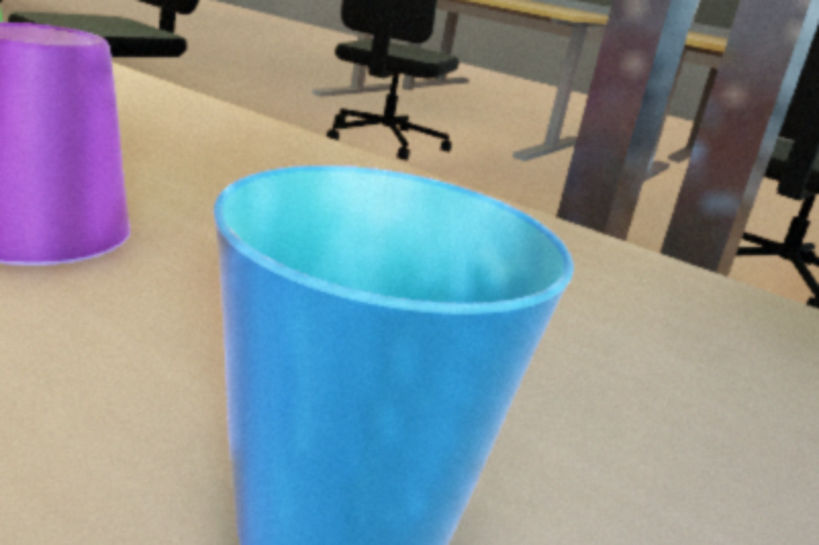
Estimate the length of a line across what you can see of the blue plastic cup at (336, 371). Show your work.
Physical size ≈ 6.1 cm
Edges: (222, 319), (493, 443)
Size in the image = √((493 - 222)² + (443 - 319)²) = 298 px
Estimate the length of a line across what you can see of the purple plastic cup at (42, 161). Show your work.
Physical size ≈ 9.9 cm
Edges: (28, 265), (61, 26)
Size in the image = √((61 - 28)² + (265 - 26)²) = 241 px
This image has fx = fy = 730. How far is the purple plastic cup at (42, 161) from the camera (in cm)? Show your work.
Depth = focal length × physical size / size in the image = 730 × 9.9 / 241 = 30.0 cm
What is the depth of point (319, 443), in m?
0.139
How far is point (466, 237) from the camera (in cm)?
18.8
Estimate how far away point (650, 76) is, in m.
0.591
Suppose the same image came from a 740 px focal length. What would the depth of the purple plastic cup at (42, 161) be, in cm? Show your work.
Depth = focal length × physical size / size in the image = 740 × 9.9 / 241 = 30.4 cm
